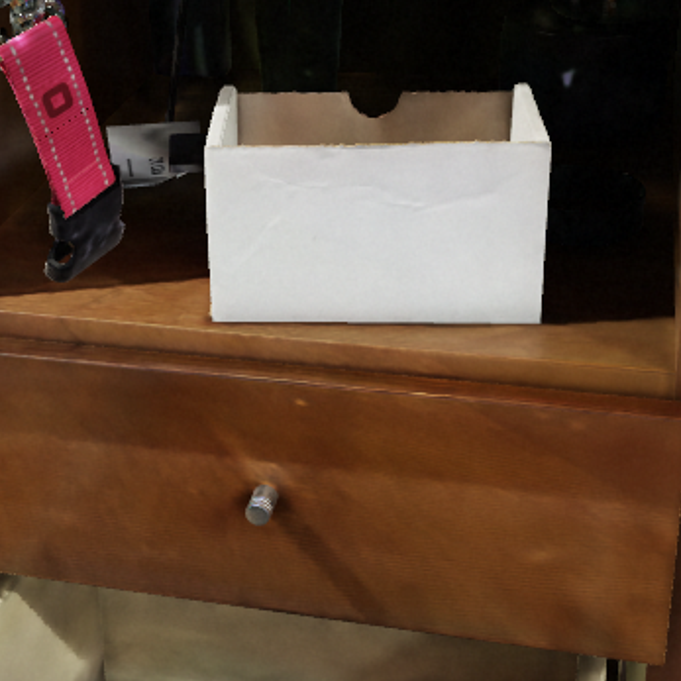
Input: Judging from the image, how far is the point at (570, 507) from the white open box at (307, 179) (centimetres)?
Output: 17.5 cm
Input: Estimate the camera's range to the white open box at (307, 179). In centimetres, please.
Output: 62.9 cm
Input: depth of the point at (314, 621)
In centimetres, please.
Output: 86.2 cm
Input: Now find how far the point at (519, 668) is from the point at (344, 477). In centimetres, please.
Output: 24.4 cm
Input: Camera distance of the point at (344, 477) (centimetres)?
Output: 65.8 cm
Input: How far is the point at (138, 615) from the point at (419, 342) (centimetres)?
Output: 32.7 cm
